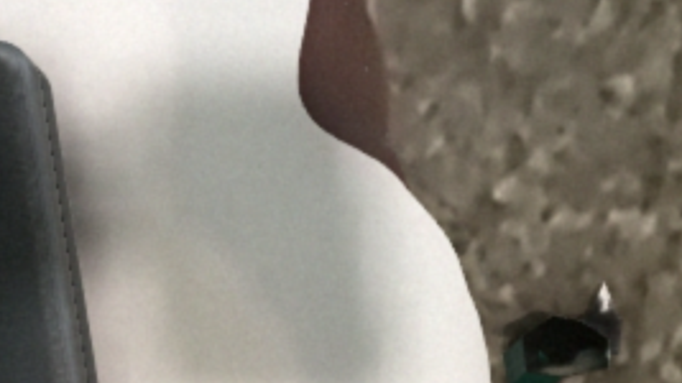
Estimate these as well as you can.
- measured depth of the spot at (606,6) (mm): 378
- viewer distance to the spot at (363,371) (mm): 360
- the spot at (284,231) depth value (mm): 376
- range to the spot at (366,75) (mm): 386
- the spot at (461,228) distance from lens (mm): 367
- line length the spot at (284,231) to the spot at (606,6) (mm): 92
- the spot at (486,320) camera depth (mm): 358
- distance camera to the spot at (90,77) (mm): 404
